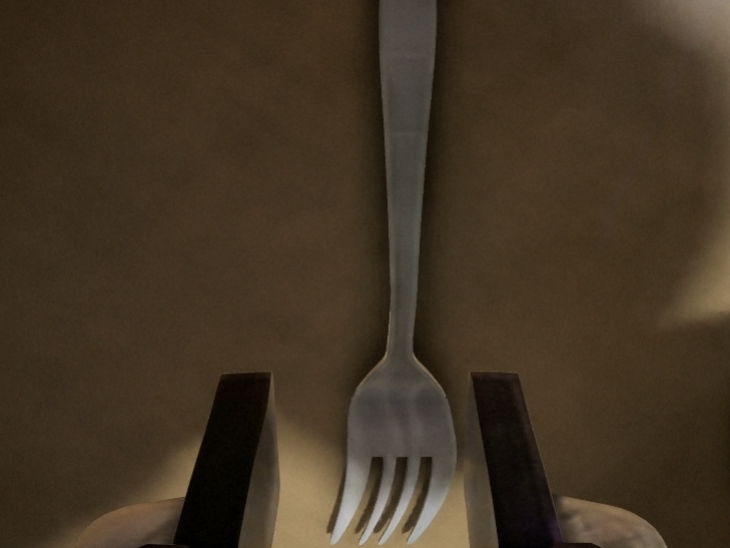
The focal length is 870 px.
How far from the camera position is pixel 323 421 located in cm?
20.6

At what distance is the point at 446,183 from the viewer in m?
0.182

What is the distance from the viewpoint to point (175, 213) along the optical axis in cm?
18.4

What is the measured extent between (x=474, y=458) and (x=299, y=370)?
0.090 m

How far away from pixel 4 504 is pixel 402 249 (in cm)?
12.0

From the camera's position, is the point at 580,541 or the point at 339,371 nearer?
the point at 580,541

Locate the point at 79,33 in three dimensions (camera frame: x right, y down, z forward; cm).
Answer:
(-5.5, -4.6, 16.9)

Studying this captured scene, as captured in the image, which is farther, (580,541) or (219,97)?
(219,97)

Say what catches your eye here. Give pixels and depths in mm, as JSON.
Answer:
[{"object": "white plastic fork", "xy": [394, 400], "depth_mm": 200}]

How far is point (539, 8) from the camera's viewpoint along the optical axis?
0.167 metres

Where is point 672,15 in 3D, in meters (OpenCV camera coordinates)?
(0.059, -0.050, 0.168)

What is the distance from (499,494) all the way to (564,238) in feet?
0.322

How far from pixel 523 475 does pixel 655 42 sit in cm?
10.4

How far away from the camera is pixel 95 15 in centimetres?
16.8

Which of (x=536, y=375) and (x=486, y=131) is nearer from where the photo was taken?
(x=486, y=131)

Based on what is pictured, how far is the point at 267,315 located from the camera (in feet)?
0.637

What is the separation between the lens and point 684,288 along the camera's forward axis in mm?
192

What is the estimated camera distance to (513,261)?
0.189 metres
